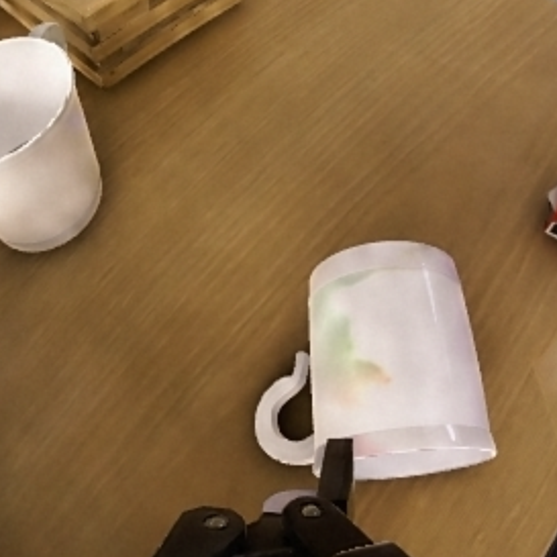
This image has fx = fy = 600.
The depth of the white mug at column 421, row 376 is 20.2 centimetres.
With the point at column 174, row 378 set to zero depth, the point at column 213, row 43 sits at 8.5 centimetres.
The camera sees the point at column 129, row 466 at a depth of 25.3 centimetres.
The point at column 254, row 494 and the point at column 262, row 11 differ in depth, and the closer of them is the point at column 254, row 494.
Taking depth into account, the white mug at column 421, row 376 and the point at column 213, row 43 are 25.3 centimetres apart.
Relative to the camera, the point at column 413, row 553 sits at a depth of 23.9 centimetres.
The camera is separated from the point at column 141, row 349 by 27.5 centimetres.
